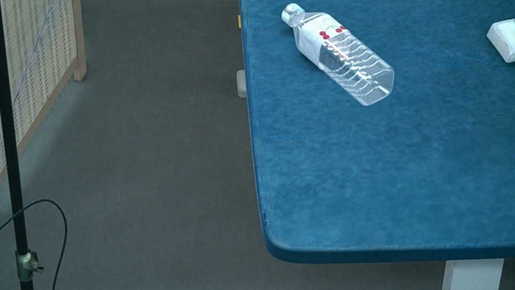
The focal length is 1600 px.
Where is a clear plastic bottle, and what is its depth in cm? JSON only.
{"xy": [315, 28], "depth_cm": 246.5}
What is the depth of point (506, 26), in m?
2.522
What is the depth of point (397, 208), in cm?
227.3
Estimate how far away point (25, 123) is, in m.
3.346
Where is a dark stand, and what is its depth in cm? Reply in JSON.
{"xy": [5, 111], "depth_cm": 215.5}
